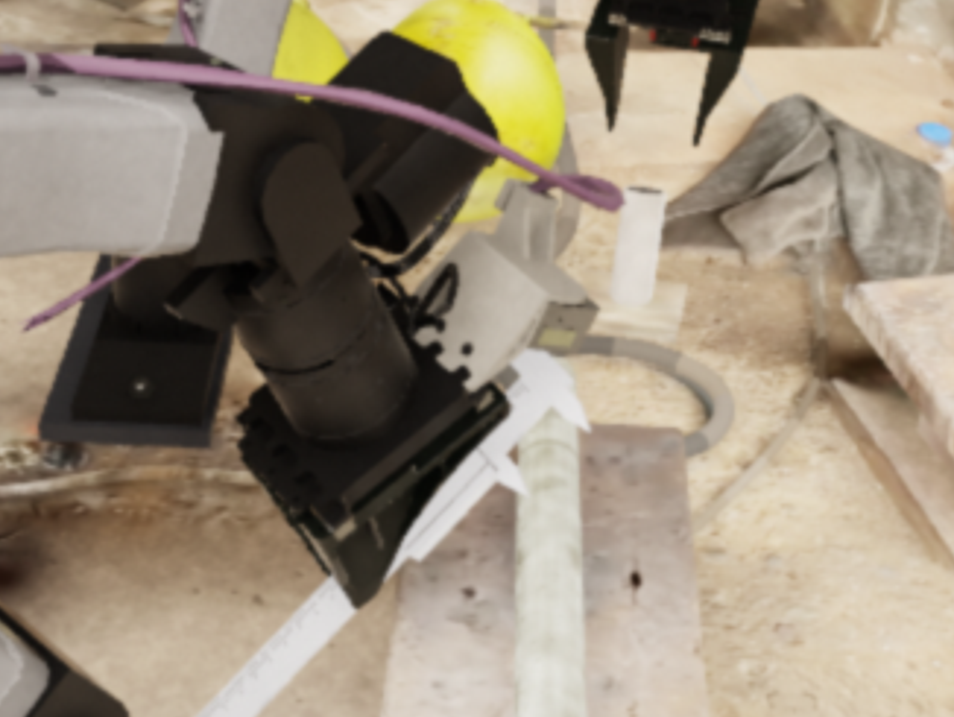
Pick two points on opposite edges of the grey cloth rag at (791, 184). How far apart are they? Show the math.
Actual size ≈ 18.5 cm
Edge pixels: (708, 175), (944, 202)
Apparent size = sqrt((944 - 708)^2 + (202 - 175)^2) = 238 px
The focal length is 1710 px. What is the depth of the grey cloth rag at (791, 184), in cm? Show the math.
Depth = focal length * actual size / apparent size = 1710 * 18.5 / 238 = 132.9 cm
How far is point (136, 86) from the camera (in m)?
0.558
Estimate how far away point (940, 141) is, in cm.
144.2
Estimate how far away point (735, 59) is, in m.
1.114
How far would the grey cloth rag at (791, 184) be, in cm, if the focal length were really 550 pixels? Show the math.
Depth = focal length * actual size / apparent size = 550 * 18.5 / 238 = 42.8 cm
